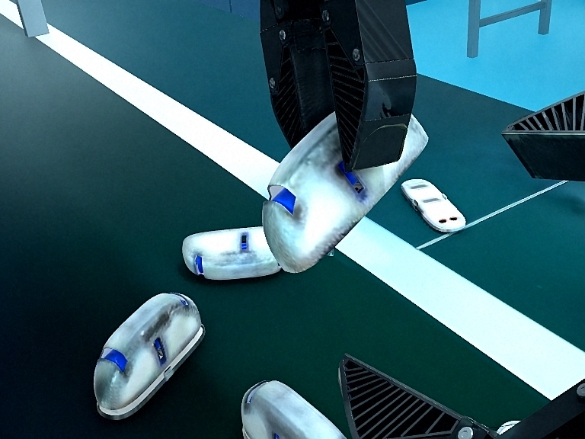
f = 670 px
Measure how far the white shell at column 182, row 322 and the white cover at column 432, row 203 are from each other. 27.1 centimetres.
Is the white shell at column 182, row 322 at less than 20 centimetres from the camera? No.
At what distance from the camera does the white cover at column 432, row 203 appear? 61.9 centimetres.
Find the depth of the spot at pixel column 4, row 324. 52.4 centimetres.
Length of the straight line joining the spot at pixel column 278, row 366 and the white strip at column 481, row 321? 14.8 centimetres.
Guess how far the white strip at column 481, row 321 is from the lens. 47.8 centimetres.
